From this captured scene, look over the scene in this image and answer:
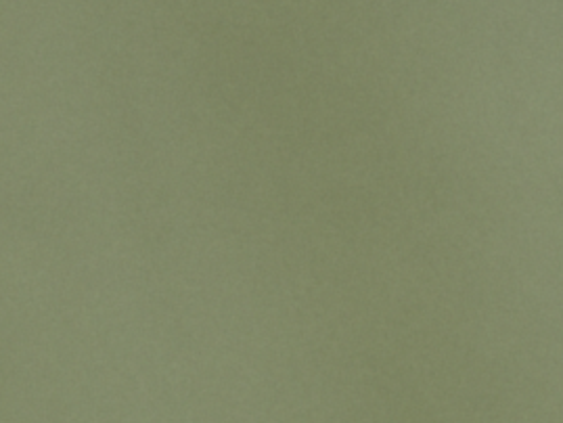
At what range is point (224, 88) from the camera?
0.96 m

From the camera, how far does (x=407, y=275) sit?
964mm

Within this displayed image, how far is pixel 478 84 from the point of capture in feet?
3.20

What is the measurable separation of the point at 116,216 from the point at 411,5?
0.208 feet

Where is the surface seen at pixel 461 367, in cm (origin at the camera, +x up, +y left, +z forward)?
(-2.5, -2.8, 96.3)

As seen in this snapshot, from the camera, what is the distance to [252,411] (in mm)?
949

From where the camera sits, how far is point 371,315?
960mm

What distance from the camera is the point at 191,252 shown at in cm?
95.2

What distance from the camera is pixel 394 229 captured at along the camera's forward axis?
3.167 feet

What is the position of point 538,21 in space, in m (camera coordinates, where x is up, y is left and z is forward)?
(0.030, -0.041, 0.983)

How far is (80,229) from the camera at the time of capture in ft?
3.10

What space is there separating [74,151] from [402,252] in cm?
5.6

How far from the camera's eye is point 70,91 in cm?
95.2

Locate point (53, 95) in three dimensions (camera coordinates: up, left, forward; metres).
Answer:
(0.018, 0.035, 0.950)
